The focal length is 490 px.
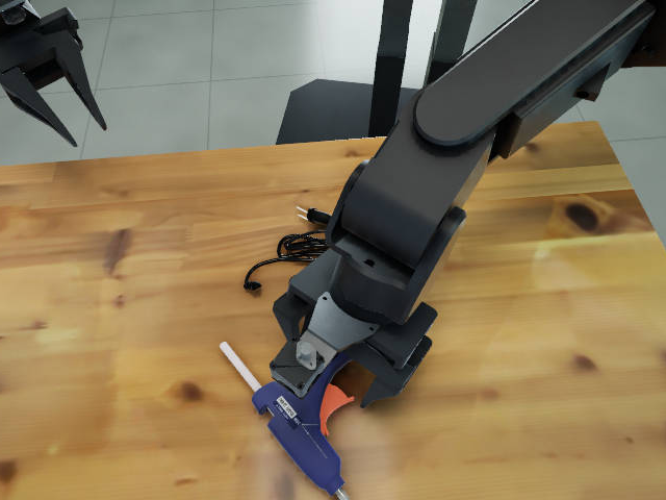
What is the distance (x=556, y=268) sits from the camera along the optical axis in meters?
0.499

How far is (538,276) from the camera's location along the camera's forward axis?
1.621ft

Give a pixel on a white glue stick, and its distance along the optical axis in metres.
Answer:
[229, 355], 0.431 metres

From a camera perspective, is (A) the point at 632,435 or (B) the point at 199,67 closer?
(A) the point at 632,435

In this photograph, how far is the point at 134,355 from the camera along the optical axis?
446mm

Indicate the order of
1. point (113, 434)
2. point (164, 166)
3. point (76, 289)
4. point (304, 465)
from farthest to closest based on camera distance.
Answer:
point (164, 166) > point (76, 289) > point (113, 434) > point (304, 465)

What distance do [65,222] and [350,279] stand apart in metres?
0.363

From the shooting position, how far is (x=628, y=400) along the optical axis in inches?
17.05

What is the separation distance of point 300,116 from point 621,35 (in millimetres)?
1023

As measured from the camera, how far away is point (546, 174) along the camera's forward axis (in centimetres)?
56.1

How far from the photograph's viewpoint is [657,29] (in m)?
0.308

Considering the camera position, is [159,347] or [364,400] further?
[159,347]

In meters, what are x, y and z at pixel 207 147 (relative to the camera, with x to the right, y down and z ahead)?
(-0.398, -0.325, 1.536)

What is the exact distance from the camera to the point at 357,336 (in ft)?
1.098

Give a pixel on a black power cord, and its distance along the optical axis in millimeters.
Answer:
(291, 258), 492 millimeters

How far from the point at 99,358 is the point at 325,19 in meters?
1.745

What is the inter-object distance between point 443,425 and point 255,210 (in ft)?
0.931

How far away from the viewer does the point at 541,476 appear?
1.315 ft

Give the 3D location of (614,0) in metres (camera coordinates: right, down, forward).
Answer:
(0.161, -0.143, 0.290)
